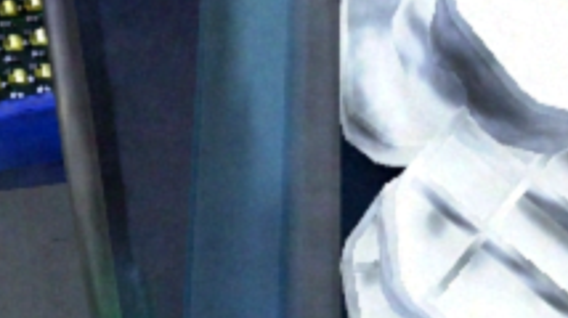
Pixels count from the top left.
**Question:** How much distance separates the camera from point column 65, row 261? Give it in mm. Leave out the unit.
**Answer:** 854

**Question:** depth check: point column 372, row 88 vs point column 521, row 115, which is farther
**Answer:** point column 372, row 88

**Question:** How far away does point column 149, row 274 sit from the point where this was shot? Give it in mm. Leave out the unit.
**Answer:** 169

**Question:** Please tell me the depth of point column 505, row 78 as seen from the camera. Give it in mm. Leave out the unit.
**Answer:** 80

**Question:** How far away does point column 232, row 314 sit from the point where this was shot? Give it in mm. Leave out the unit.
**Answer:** 60

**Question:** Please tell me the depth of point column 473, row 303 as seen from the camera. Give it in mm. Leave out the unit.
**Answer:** 91

